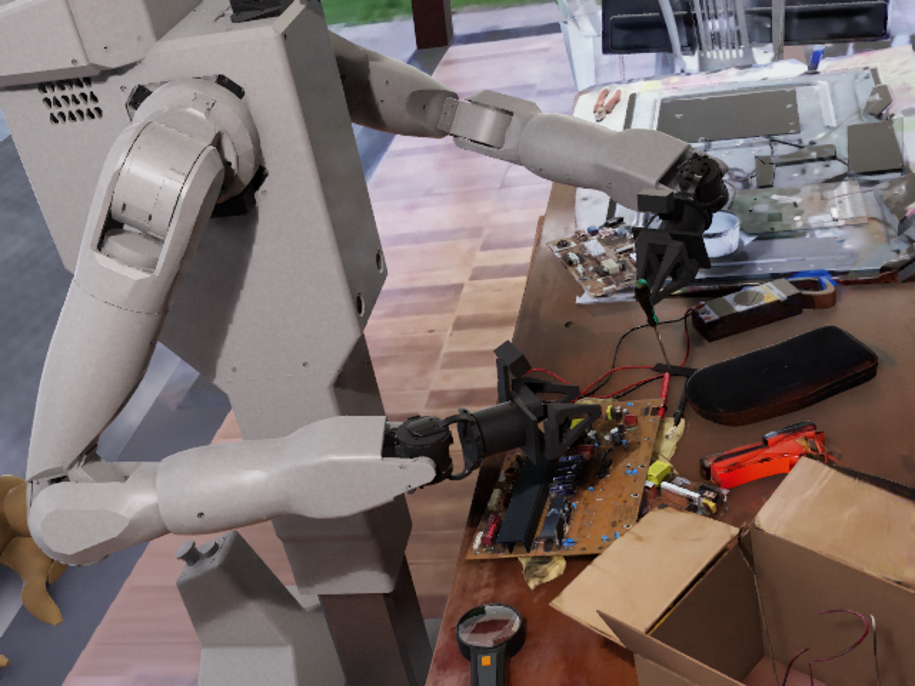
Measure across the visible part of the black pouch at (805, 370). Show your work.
Real span ≈ 28.1 cm
Endpoints: (686, 397), (876, 355)
Span in the image = √((876 - 686)² + (397 - 355)²) = 195 px
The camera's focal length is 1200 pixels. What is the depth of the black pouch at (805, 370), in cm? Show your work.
Distance from the camera = focal length × real span / span in the image = 1200 × 28.1 / 195 = 172.9 cm
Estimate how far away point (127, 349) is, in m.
1.366
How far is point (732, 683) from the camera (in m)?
0.989
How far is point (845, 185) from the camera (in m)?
2.229
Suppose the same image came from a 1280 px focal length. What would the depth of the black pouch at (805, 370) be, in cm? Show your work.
Distance from the camera = focal length × real span / span in the image = 1280 × 28.1 / 195 = 184.5 cm
